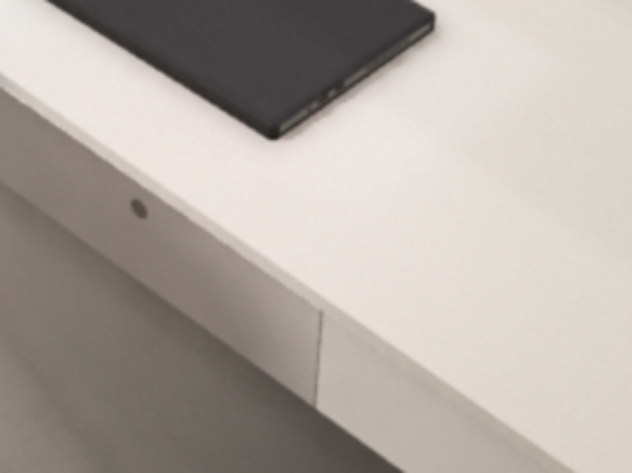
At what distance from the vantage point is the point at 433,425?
2.387m

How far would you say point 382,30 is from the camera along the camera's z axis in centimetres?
264.5

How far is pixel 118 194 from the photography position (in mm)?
2562

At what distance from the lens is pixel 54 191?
2.640 meters

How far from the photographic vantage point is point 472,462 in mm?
2372

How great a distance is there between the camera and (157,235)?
254.9cm

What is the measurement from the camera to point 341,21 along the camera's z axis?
8.699 feet

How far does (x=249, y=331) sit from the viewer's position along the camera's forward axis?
251.8 cm

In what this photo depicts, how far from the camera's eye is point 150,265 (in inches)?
101.66
